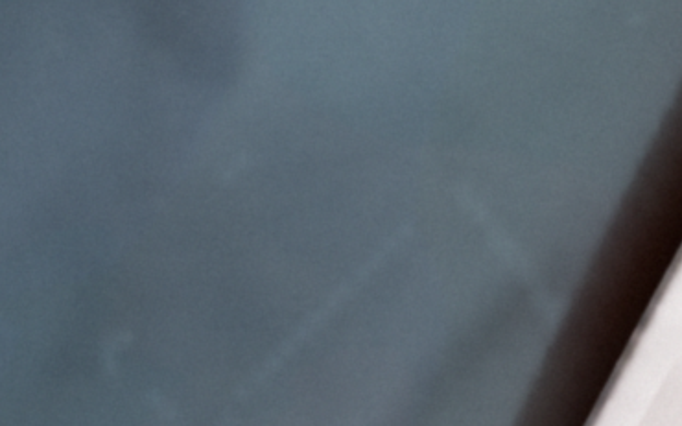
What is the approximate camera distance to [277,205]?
165mm

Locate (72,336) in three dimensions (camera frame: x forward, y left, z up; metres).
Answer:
(0.173, 0.040, -0.018)

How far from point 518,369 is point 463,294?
1.9 cm

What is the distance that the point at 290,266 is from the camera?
171mm

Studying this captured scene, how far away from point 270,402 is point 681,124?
73 mm

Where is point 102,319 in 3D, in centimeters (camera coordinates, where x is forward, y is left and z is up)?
(17.2, 3.5, -1.6)

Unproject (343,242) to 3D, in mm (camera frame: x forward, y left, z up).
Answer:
(170, 0, -4)

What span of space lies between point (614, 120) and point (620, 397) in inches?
1.61

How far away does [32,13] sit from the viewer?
14.4 cm

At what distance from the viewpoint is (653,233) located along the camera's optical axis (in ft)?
0.58

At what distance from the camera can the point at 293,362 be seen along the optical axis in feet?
0.60

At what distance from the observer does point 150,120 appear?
0.15m

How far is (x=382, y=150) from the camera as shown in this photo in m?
0.16

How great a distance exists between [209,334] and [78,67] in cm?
4.8

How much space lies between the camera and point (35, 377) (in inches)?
6.92

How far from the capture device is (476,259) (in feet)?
0.58

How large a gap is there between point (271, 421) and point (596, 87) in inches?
2.82

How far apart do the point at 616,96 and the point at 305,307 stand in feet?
0.17
